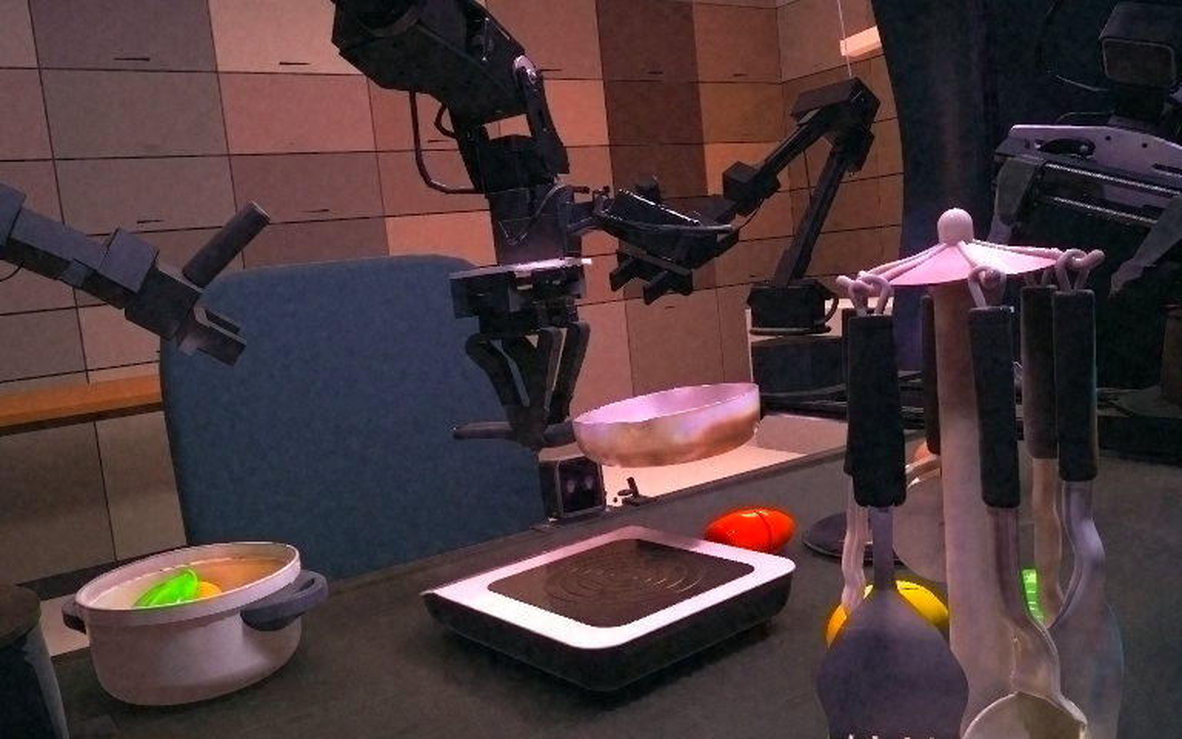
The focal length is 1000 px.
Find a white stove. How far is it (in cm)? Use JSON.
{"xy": [594, 601], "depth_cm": 52.0}
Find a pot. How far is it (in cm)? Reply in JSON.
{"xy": [271, 610], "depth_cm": 53.0}
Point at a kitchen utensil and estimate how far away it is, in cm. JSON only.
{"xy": [996, 357], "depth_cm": 29.0}
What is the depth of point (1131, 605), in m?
0.53
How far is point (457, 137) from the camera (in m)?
0.63
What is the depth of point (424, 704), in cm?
49.9
